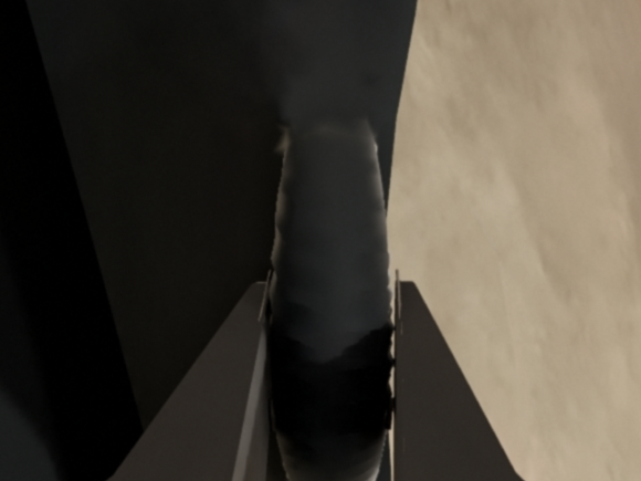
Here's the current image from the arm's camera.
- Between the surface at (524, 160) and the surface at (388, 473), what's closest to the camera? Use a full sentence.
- Of the surface at (524, 160) and the surface at (388, 473), the one in front from the camera's view is the surface at (388, 473).
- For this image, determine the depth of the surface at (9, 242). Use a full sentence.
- The z-distance from the camera to the surface at (9, 242) is 0.151 meters.
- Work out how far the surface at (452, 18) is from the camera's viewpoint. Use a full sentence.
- The z-distance from the camera to the surface at (452, 18) is 0.269 meters.
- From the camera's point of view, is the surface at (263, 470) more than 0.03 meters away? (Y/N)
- Y
